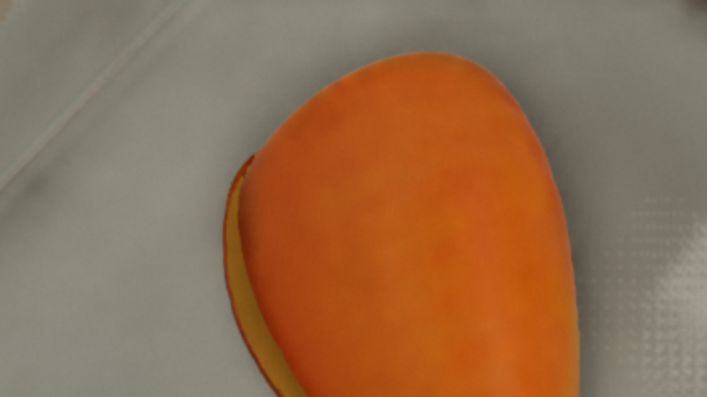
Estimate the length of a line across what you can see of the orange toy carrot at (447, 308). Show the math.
Real size ≈ 4.3 cm
Opposite edges: (248, 349), (574, 283)
Size in the image = √((574 - 248)² + (349 - 283)²) = 333 px
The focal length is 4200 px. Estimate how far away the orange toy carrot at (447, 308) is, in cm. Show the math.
Distance from the camera = focal length · real size / size in the image = 4200 · 4.3 / 333 = 54.2 cm
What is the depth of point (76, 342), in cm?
53.7
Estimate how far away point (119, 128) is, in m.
0.555
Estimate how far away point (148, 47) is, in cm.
56.1
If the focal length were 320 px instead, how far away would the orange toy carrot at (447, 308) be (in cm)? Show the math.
Distance from the camera = focal length · real size / size in the image = 320 · 4.3 / 333 = 4.1 cm
